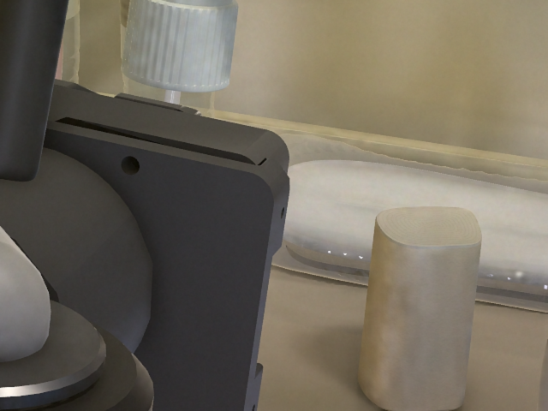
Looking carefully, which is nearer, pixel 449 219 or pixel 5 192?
pixel 5 192

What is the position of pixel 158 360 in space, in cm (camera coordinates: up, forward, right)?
(-3.3, 37.3, -2.4)

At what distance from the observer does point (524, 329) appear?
1017 millimetres

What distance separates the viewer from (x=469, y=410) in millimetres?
940

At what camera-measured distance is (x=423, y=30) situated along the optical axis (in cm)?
110.4

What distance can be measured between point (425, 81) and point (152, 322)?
0.763m

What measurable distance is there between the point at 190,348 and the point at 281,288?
683 millimetres

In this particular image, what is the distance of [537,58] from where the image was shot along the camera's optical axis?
3.571 ft

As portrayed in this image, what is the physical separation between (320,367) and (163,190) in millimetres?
621

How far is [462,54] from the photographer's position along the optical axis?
110.2 cm

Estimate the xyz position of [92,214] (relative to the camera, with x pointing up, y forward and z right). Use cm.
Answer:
(-0.2, 35.2, -3.6)

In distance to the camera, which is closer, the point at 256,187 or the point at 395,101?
the point at 256,187

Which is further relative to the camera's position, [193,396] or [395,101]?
[395,101]

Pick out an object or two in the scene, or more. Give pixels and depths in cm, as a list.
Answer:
- small rounded block (441, 275): 89.8 cm

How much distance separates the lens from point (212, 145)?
367 millimetres

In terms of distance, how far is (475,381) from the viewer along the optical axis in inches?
38.03

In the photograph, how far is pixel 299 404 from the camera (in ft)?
3.087

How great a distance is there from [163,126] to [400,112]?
76.0cm
